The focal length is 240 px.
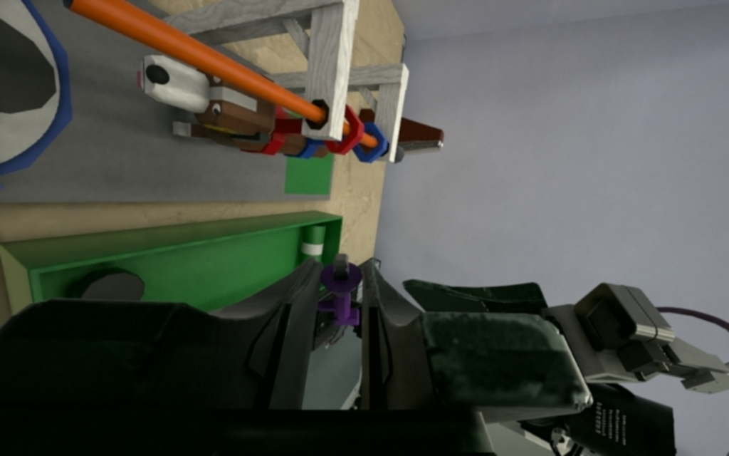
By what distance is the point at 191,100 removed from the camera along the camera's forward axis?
0.14m

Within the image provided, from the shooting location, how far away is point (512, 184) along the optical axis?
2.266 feet

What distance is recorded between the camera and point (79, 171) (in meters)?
0.20

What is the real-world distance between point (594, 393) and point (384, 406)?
264 mm

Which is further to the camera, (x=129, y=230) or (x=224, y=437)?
(x=129, y=230)

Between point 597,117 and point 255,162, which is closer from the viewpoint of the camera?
point 255,162

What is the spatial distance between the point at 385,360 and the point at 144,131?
11.65 inches

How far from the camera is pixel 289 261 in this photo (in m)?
0.46

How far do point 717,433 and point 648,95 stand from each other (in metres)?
0.82

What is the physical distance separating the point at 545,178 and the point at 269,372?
0.80 meters

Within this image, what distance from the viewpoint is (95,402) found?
0.084 feet

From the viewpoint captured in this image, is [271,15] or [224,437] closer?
[224,437]

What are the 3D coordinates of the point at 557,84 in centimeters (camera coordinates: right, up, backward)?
(49.5, 36.7, -61.5)

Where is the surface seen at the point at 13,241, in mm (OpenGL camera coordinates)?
(-260, -10, -178)

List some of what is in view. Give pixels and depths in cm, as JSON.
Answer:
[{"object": "bar", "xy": [147, 28], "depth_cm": 7.5}, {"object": "brown wooden metronome", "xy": [428, 134], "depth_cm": 52.0}, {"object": "dog", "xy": [235, 120], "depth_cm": 15.0}, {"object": "blue ring connector", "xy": [368, 158], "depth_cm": 24.0}]

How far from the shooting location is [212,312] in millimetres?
65

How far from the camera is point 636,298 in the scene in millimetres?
172

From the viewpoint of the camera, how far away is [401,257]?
877 millimetres
